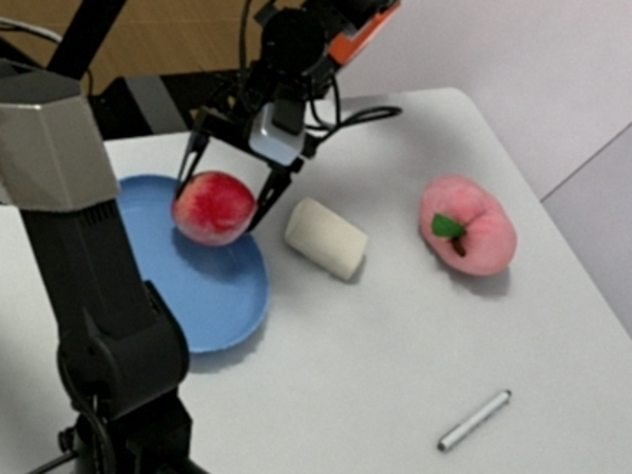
Prompt: What's the camera's distance to the pink plush peach near (455,212)? Measure in cm. Reply in plain English.
Response: Approximately 120.7 centimeters.

Prompt: what is distance between the pink plush peach near (455,212) and point (46,285)
Measure in cm. Reply in plain English.
Response: The distance is about 66.3 centimeters.

Prompt: Depth of point (486,178) minus depth of point (380,287)? Measure in cm. Reply in plain English.
Response: Point (486,178) sits 22.2 centimeters further back.

